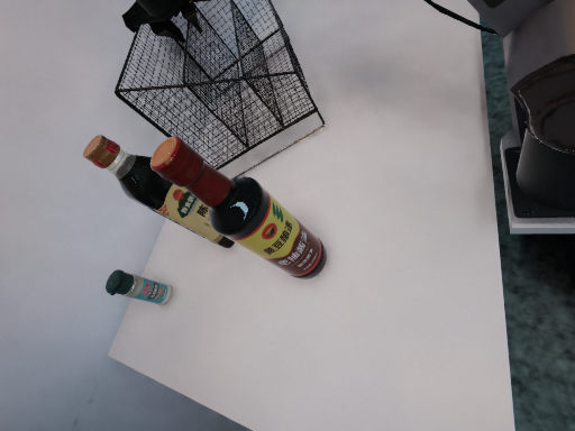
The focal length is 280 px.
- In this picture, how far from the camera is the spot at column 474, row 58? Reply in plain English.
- Seen from the camera, the spot at column 474, row 58 lies at a depth of 0.401 m.
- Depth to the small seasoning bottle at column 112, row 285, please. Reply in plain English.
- The camera is separated from the small seasoning bottle at column 112, row 285 by 0.421 m.
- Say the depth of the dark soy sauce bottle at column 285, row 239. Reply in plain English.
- The depth of the dark soy sauce bottle at column 285, row 239 is 0.290 m.
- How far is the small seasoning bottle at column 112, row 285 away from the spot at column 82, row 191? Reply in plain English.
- A string stretched from the small seasoning bottle at column 112, row 285 to the spot at column 82, row 191 would measure 0.189 m.
